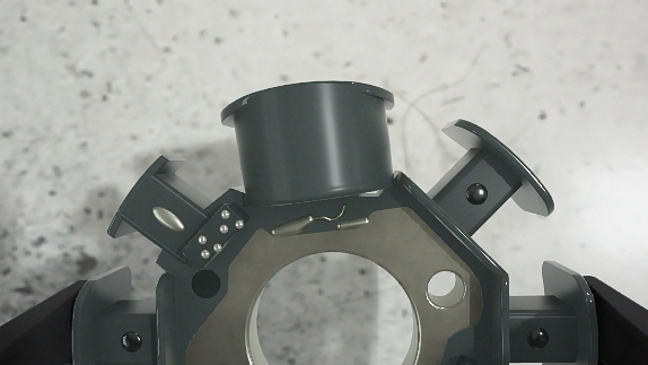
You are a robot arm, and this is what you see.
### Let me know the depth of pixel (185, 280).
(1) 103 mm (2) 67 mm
(1)

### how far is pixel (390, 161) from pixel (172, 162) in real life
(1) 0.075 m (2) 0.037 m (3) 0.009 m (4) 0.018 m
(2)

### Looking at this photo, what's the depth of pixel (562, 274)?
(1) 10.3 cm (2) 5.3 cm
(1)

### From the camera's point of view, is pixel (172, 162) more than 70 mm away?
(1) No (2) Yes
(2)

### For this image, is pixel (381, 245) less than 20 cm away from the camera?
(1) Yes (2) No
(1)

